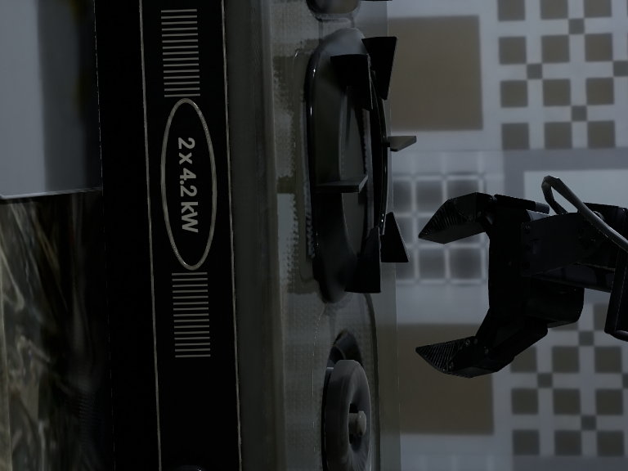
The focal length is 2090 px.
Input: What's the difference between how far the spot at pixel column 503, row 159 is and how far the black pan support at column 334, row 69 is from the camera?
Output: 0.36m
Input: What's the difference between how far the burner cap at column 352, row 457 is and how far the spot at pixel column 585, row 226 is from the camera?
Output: 0.27m
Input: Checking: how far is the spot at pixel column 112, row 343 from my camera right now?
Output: 1.58m
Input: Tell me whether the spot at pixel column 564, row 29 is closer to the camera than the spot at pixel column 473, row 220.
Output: no
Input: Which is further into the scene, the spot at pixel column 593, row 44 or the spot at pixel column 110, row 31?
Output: the spot at pixel column 593, row 44
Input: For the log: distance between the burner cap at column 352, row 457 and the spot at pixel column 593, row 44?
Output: 0.50m
